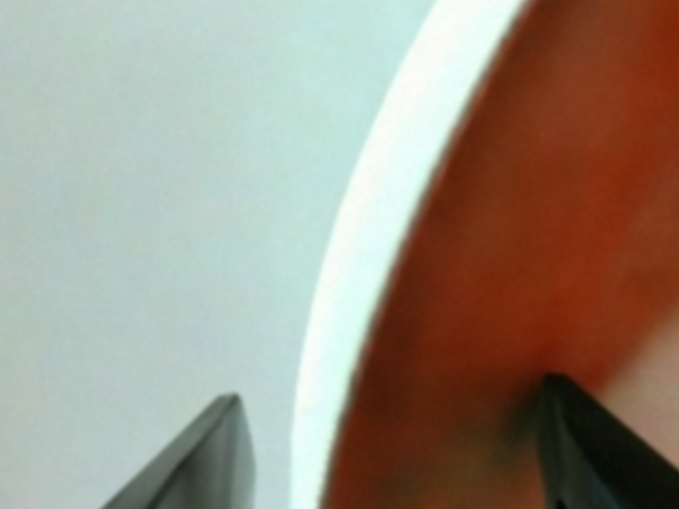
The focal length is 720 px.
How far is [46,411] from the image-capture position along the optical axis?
14.67 inches

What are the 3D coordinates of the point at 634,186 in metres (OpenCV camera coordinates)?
(0.037, -0.009, 0.087)

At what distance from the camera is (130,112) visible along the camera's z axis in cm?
34.9

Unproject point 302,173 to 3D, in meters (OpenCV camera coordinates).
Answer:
(-0.016, -0.041, 0.350)

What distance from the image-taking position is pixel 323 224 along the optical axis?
0.353 m

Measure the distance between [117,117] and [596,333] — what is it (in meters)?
0.299

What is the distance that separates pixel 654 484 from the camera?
64mm

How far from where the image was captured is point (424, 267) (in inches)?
3.00

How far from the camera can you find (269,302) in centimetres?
36.0

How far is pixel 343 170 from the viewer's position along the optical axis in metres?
0.349

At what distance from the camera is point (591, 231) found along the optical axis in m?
0.087

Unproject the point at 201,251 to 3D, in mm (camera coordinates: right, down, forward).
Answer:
(-65, -3, 358)

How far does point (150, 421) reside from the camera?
371mm
